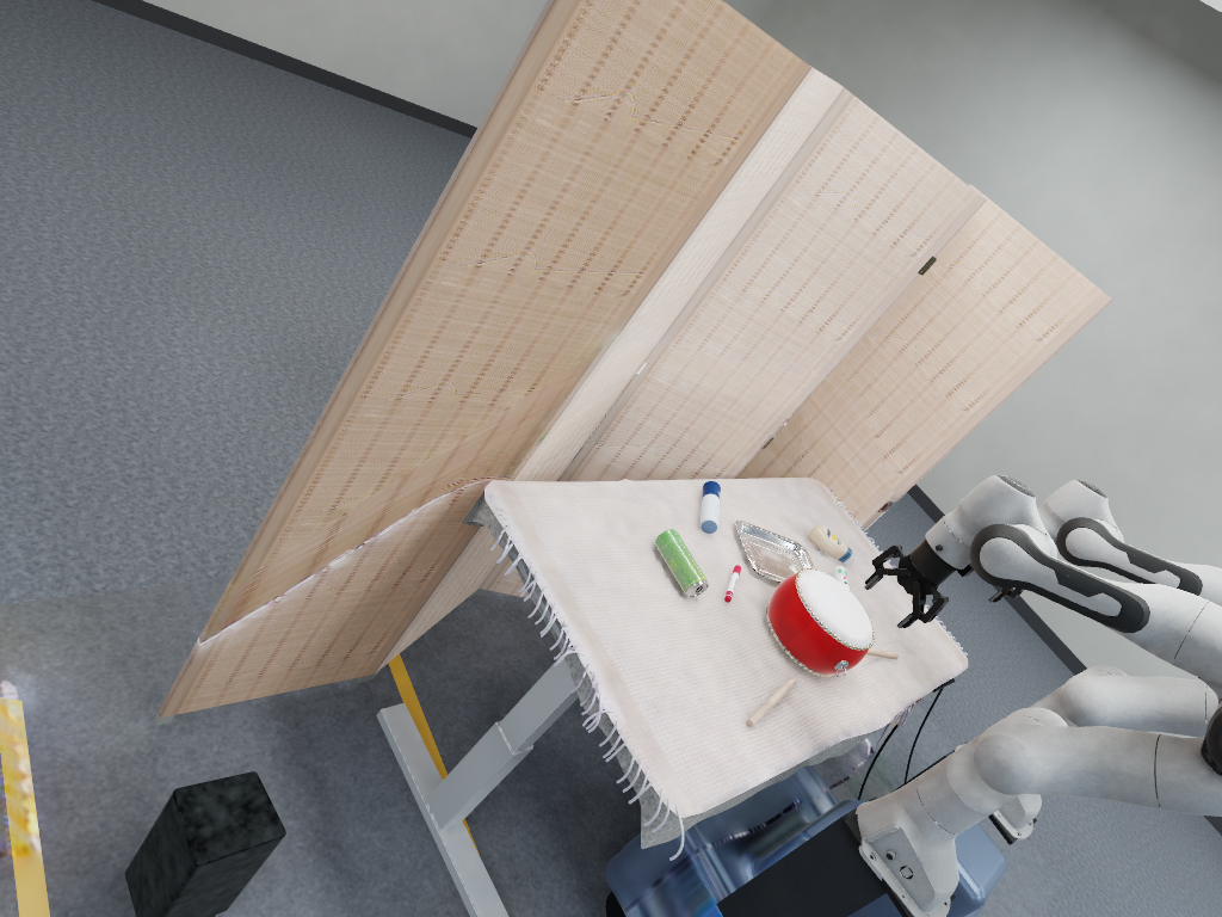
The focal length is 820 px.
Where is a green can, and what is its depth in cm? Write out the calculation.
Pixel: (678, 555)
Edges: (662, 532), (700, 593)
Size in pixels = √((700 - 662)² + (593 - 532)²) = 72 px
Actual size ≈ 15.3 cm
Depth = focal length · actual size / size in pixels = 820 · 15.3 / 72 = 174.2 cm
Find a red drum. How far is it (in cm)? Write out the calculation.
Pixel: (829, 631)
Edges: (781, 582), (856, 663)
Size in pixels = √((856 - 781)² + (663 - 582)²) = 110 px
Actual size ≈ 23.2 cm
Depth = focal length · actual size / size in pixels = 820 · 23.2 / 110 = 172.9 cm
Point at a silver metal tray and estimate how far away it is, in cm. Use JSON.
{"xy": [770, 557], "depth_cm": 208.8}
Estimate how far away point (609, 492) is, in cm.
187.0
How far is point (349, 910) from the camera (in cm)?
164.5
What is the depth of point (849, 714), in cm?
178.2
